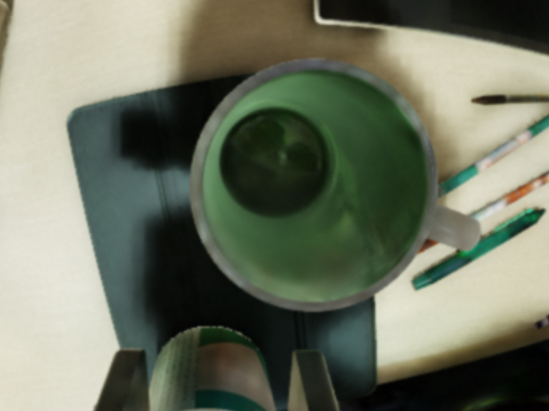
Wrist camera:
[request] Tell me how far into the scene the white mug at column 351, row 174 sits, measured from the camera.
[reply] 9.4 inches.
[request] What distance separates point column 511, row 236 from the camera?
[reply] 12.8 inches.
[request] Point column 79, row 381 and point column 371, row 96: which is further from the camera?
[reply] Point column 79, row 381.
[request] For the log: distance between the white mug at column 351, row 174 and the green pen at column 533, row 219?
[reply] 7.7 inches.
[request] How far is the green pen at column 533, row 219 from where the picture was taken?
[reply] 12.8 inches.
